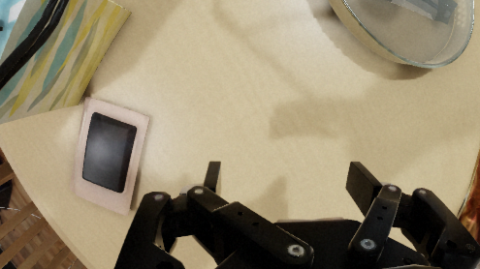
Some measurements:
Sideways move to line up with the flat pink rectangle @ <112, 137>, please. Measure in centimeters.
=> About 15.4 cm to the left.
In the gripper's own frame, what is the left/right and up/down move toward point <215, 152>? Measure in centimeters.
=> It's 5.5 cm to the left and 1.4 cm down in the gripper's frame.
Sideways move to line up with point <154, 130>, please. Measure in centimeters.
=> About 11.4 cm to the left.
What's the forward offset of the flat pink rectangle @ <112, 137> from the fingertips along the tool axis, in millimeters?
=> Estimated 50 mm.
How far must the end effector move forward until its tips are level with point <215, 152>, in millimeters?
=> Point <215, 152>: 64 mm.
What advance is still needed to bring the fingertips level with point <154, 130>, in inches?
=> Approx. 2.6 in.
